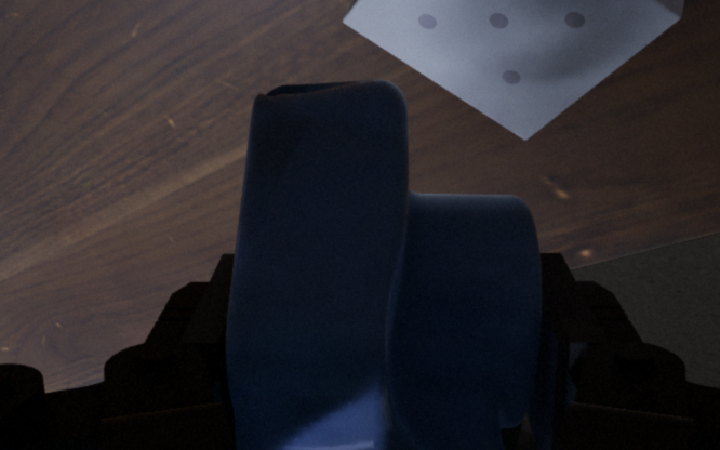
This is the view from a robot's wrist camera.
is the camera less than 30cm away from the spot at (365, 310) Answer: yes
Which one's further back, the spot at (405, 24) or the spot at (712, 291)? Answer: the spot at (712, 291)
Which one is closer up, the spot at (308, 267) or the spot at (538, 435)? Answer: the spot at (308, 267)
